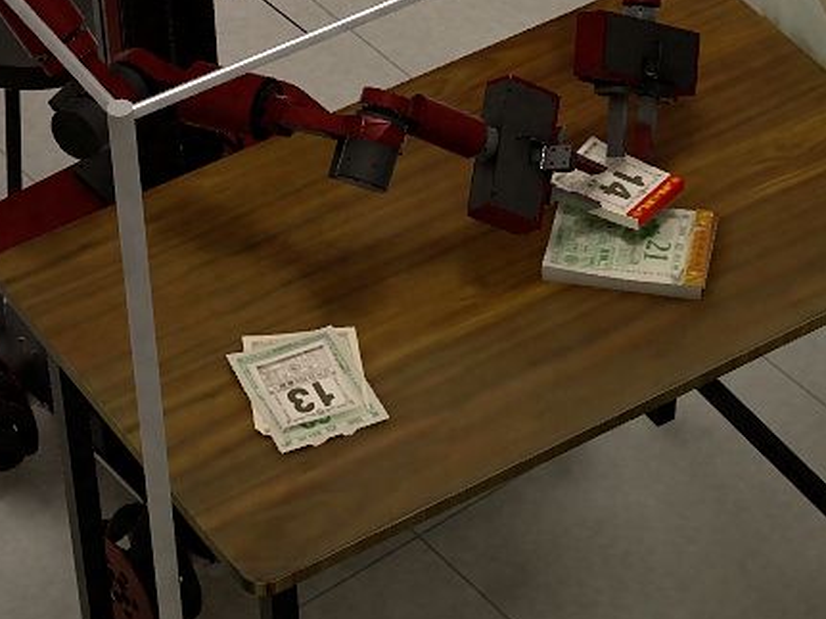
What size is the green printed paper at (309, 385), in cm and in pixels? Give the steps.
True size ≈ 12.6 cm
Edge pixels: (253, 404), (360, 369)
Size in pixels = √((360 - 253)² + (404 - 369)²) = 113 px
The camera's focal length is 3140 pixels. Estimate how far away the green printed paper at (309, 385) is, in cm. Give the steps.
Depth = focal length × true size / size in pixels = 3140 × 12.6 / 113 = 350.1 cm
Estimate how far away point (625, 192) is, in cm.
355.4
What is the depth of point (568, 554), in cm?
422.5
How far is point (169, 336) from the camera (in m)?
3.472
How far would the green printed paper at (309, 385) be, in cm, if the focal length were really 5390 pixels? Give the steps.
Depth = focal length × true size / size in pixels = 5390 × 12.6 / 113 = 601.0 cm
